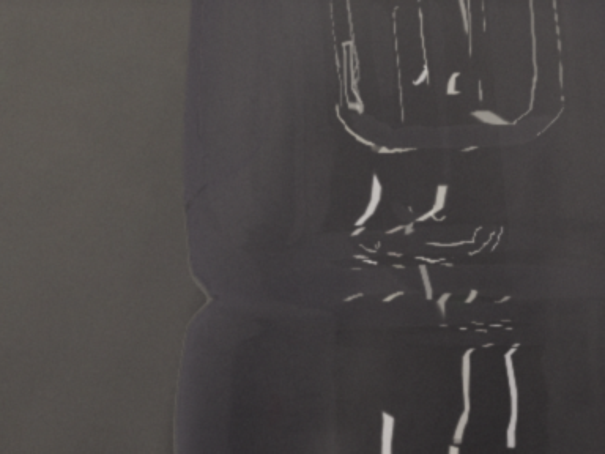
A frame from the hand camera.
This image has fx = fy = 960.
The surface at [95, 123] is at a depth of 19.9 cm.
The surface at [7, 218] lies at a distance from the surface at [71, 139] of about 2.1 cm.
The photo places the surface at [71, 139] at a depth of 20.0 cm.
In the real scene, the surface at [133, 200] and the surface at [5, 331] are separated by 3.7 cm, point to point.
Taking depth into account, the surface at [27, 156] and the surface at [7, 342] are 3.9 cm apart.
